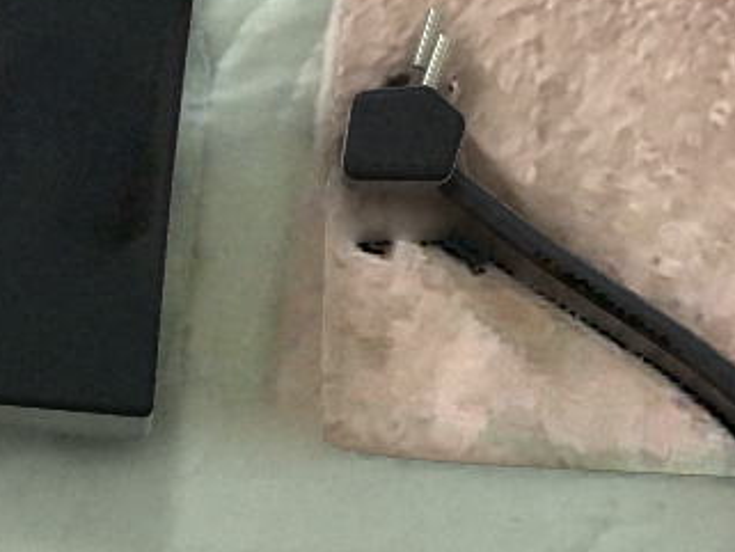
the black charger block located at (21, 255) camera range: 29.5 in
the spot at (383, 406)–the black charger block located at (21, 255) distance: 3.9 in
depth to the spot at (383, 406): 30.8 in
